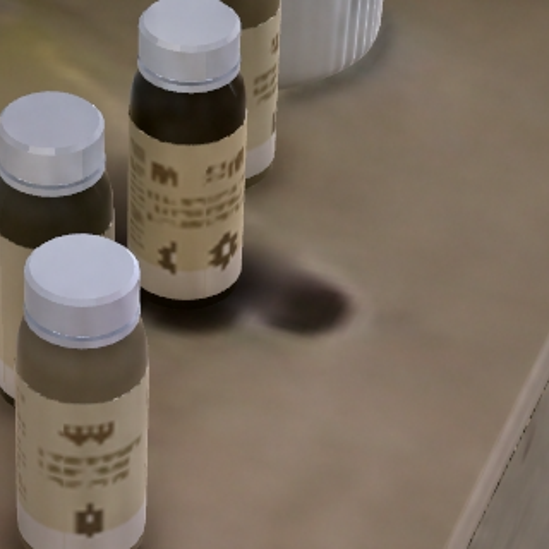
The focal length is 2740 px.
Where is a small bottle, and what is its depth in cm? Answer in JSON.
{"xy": [210, 126], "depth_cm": 87.6}
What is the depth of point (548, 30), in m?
1.065
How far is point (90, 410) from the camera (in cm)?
78.1
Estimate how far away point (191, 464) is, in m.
0.863
